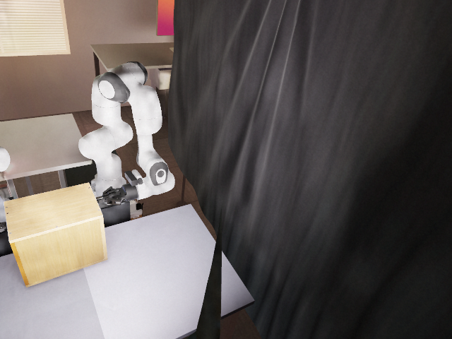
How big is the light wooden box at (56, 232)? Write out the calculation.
Real size: about 32.7 cm
Edges: (47, 192), (66, 273)
Apparent size = sqrt((66 - 47)^2 + (273 - 192)^2) = 83 px
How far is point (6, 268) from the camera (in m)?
1.29
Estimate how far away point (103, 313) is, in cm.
120.0
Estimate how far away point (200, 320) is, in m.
1.05
